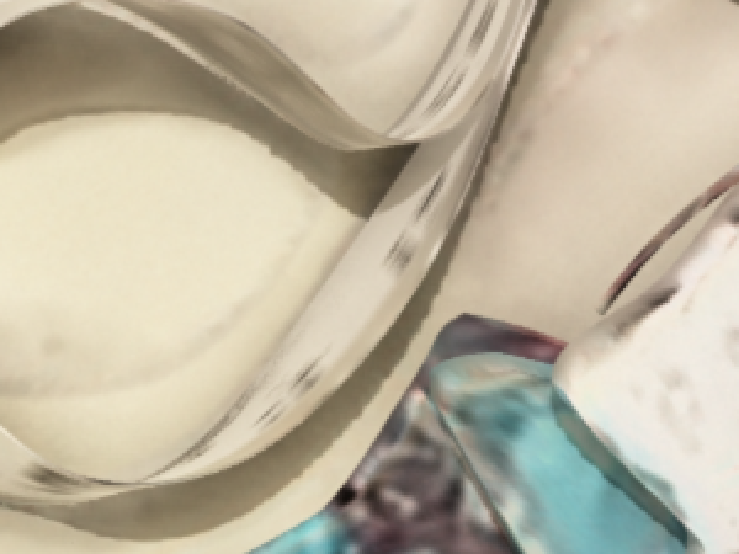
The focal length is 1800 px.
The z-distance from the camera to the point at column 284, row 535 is 217 mm.
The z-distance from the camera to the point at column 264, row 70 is 204 mm.
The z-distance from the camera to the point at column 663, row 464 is 194 mm.
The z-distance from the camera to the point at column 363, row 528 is 216 mm.
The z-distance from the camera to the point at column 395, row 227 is 211 mm.
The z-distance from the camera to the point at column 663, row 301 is 195 mm.
